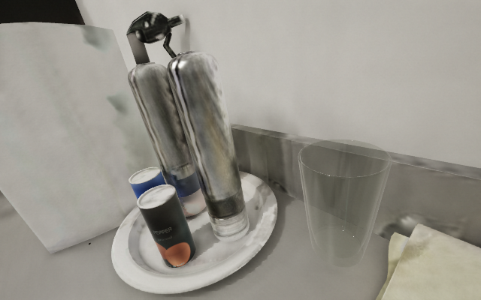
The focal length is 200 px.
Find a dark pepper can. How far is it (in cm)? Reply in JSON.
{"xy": [171, 238], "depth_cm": 21.4}
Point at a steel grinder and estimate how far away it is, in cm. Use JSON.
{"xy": [194, 90], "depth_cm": 17.6}
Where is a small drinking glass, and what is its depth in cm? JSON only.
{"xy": [345, 203], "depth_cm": 16.0}
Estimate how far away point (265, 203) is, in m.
0.286
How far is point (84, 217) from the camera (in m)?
0.289
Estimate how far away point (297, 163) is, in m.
0.278
